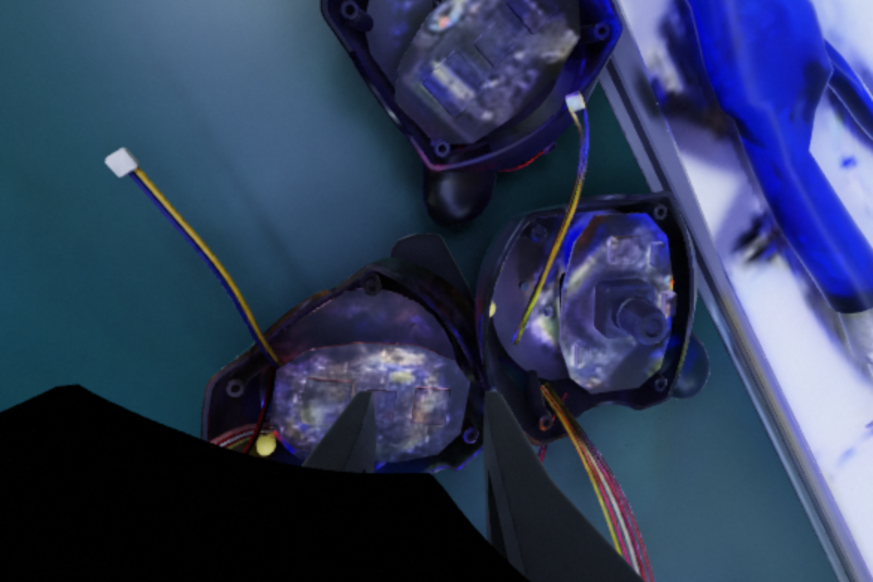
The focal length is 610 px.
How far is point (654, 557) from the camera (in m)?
0.270
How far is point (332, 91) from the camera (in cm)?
20.9
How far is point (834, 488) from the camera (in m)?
0.269
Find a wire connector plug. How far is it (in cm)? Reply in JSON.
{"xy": [126, 158], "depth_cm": 13.2}
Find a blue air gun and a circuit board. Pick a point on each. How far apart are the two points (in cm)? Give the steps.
Blue air gun: at (749, 5), depth: about 19.8 cm
Circuit board: at (493, 41), depth: about 18.7 cm
Difference in the image plane: about 8.6 cm
Depth difference = 19.8 - 18.7 = 1.1 cm
Total distance = sqrt(difference in the image plane^2 + depth difference^2) = sqrt(8.6^2 + 1.1^2) = 8.7 cm
